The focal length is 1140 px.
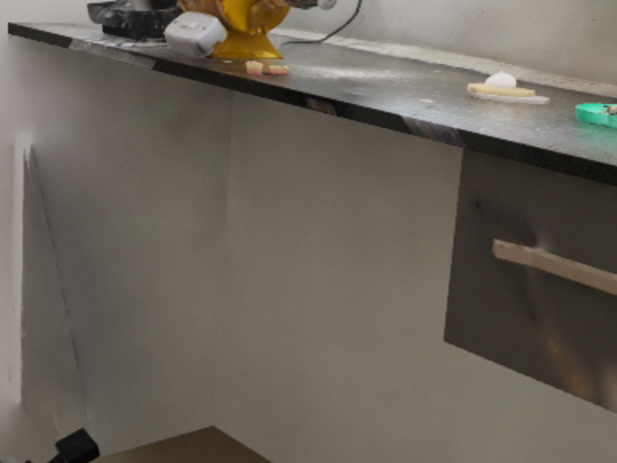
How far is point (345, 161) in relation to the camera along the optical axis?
2110 mm

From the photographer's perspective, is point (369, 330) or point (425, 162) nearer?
point (425, 162)

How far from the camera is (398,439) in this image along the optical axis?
2.082 m

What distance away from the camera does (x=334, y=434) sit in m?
2.222

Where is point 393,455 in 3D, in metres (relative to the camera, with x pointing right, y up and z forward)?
(0.156, -0.410, 2.097)

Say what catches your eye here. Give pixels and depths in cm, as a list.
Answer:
- round green tray (603, 119): 131.9 cm
- dental model (496, 88): 148.0 cm

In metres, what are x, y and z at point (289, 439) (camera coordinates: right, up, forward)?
(-0.038, -0.421, 2.335)

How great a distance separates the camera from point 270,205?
2300 mm

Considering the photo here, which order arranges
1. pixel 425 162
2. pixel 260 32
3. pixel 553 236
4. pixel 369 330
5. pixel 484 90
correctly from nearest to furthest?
pixel 553 236
pixel 484 90
pixel 260 32
pixel 425 162
pixel 369 330

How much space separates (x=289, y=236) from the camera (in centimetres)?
226.3

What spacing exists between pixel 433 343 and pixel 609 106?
72.9cm

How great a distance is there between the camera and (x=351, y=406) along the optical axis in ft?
7.128

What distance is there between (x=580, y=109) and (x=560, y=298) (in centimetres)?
28.5

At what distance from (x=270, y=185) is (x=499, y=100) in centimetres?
88.7

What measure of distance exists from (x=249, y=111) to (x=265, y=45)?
0.566 m

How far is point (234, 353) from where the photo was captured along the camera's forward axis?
8.037ft

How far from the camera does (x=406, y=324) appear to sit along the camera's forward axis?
2.032 m

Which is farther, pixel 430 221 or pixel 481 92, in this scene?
pixel 430 221
